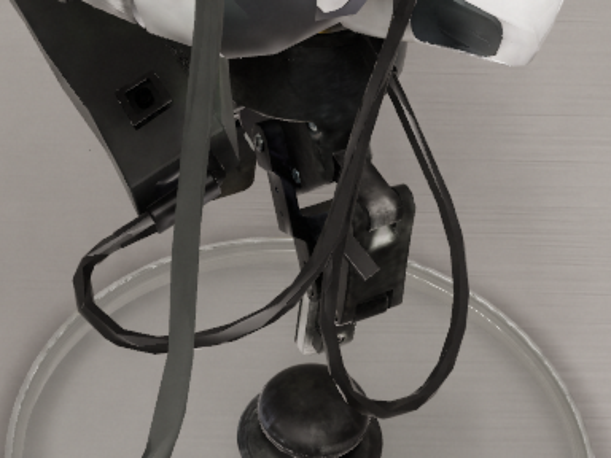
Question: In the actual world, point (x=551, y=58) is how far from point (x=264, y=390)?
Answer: 11.4 inches

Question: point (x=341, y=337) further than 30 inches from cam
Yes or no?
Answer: Yes

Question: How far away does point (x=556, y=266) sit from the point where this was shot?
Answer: 51.4 inches

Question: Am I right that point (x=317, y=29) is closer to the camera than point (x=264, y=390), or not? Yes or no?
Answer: Yes

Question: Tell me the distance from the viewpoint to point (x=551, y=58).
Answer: 54.6 inches

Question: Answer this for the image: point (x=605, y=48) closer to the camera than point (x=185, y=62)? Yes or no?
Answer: No

